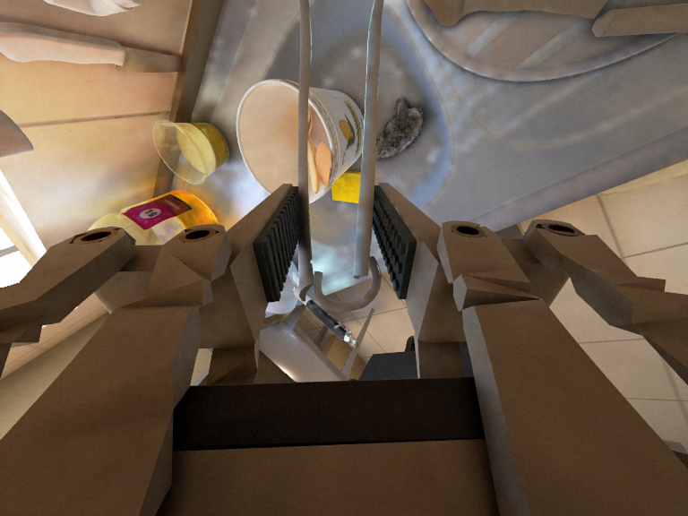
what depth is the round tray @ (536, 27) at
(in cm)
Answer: 23.2
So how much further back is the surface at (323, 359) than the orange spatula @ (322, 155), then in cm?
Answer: 117.2
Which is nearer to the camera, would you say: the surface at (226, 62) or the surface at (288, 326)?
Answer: surface at (226, 62)
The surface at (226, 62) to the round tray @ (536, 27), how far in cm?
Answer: 44.6
